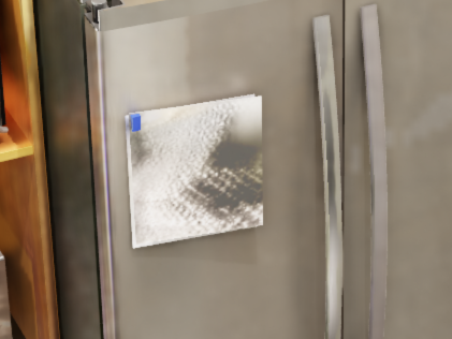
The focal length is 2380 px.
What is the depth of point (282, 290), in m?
4.09
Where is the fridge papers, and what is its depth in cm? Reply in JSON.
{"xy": [208, 151], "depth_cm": 387.3}
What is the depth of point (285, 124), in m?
3.92
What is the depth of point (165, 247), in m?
3.98
